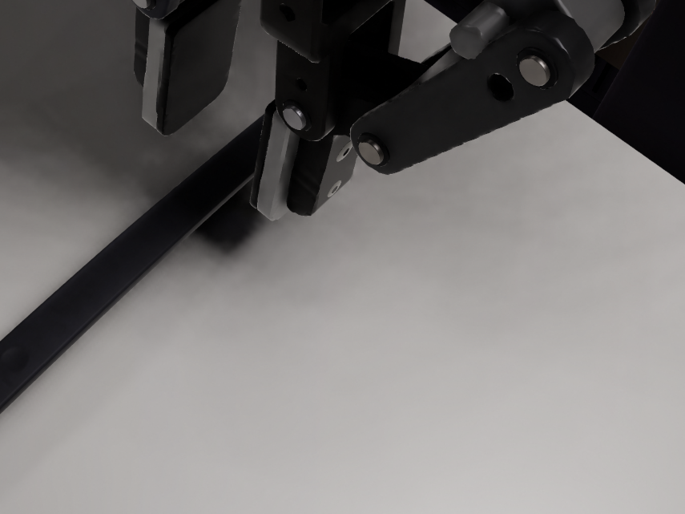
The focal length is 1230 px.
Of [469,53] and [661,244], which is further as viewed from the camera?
[661,244]

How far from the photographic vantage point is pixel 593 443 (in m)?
0.29

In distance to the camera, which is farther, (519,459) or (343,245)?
(343,245)

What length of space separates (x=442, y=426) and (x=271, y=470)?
0.04 meters

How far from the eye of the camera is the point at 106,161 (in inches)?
12.01

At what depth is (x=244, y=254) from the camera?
0.979 ft

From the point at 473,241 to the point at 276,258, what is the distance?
2.00 inches

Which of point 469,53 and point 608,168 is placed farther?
point 608,168

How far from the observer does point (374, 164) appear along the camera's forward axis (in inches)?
8.91

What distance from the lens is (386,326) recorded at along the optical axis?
11.62 inches

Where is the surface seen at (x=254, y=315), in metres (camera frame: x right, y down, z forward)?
(-0.021, 0.014, 0.291)

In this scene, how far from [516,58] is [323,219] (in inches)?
5.03

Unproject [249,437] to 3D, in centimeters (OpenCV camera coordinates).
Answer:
(-2.1, 4.0, 27.5)

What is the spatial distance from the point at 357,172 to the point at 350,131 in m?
0.09

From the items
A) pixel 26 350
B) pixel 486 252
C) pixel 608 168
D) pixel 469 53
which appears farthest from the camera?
pixel 608 168

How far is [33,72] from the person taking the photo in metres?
0.32

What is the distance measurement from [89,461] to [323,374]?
5.6 cm

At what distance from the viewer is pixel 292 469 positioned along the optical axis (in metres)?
0.27

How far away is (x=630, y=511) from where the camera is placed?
0.28 meters

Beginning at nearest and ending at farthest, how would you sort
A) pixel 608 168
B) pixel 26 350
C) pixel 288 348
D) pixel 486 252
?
pixel 26 350
pixel 288 348
pixel 486 252
pixel 608 168

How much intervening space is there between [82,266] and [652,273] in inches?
5.64

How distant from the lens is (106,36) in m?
0.32

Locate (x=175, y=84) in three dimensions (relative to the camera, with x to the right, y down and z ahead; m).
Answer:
(-0.036, -0.037, 0.263)
